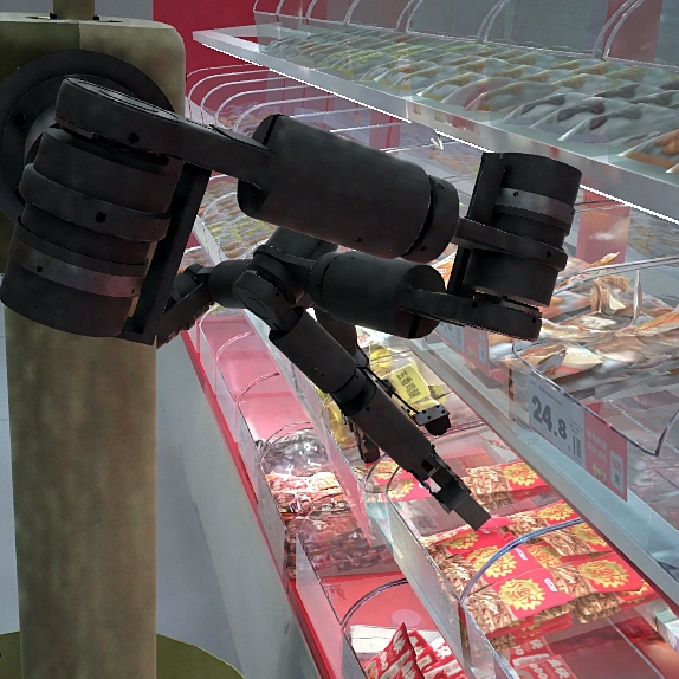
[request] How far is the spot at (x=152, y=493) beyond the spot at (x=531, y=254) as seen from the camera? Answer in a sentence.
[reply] The spot at (x=152, y=493) is farther by 370 millimetres.
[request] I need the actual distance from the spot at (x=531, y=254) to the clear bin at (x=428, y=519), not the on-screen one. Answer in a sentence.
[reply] That's roughly 577 millimetres.
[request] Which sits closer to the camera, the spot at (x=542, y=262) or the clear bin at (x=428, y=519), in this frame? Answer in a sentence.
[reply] It's the spot at (x=542, y=262).
